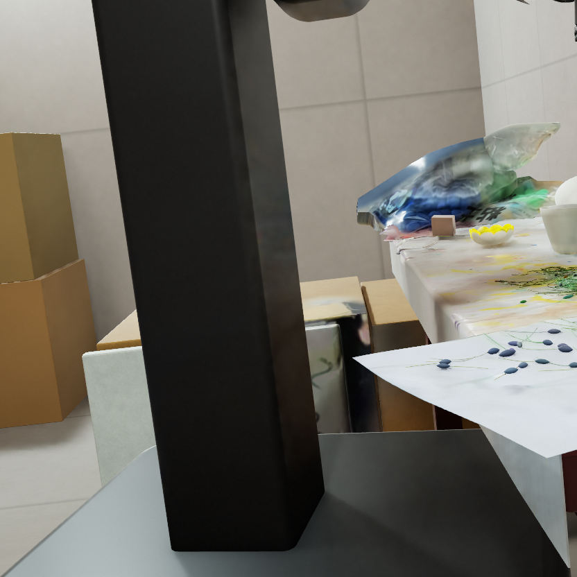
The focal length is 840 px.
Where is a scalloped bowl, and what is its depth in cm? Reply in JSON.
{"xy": [496, 231], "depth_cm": 102.1}
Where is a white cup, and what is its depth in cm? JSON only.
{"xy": [560, 227], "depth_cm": 91.2}
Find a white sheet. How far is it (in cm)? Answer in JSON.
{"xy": [506, 389], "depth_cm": 43.4}
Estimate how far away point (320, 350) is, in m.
1.510
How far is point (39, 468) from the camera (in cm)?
196.8
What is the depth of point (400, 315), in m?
1.593
